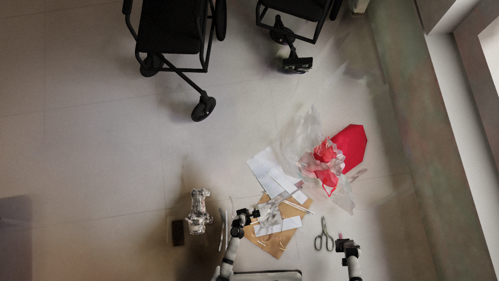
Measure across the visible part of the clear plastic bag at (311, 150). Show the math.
Physical size ≈ 53.8 cm
Opposite edges: (275, 135), (352, 168)
Apparent size = √((352 − 275)² + (168 − 135)²) = 84 px
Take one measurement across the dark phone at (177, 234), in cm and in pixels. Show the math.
Physical size ≈ 15.9 cm
Opposite edges: (177, 220), (178, 245)
Apparent size = √((178 − 177)² + (245 − 220)²) = 25 px
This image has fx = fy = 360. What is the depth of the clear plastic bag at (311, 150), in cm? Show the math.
Depth = focal length × physical size ÷ apparent size = 360 × 53.8 ÷ 84 = 230.6 cm
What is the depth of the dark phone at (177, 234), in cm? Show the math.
Depth = focal length × physical size ÷ apparent size = 360 × 15.9 ÷ 25 = 229.0 cm
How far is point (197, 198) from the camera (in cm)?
218.0
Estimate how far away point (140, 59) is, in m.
2.123
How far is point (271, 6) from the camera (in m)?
2.094
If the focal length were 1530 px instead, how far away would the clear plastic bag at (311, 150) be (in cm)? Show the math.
Depth = focal length × physical size ÷ apparent size = 1530 × 53.8 ÷ 84 = 979.9 cm
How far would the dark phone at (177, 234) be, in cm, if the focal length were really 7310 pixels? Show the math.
Depth = focal length × physical size ÷ apparent size = 7310 × 15.9 ÷ 25 = 4649.2 cm
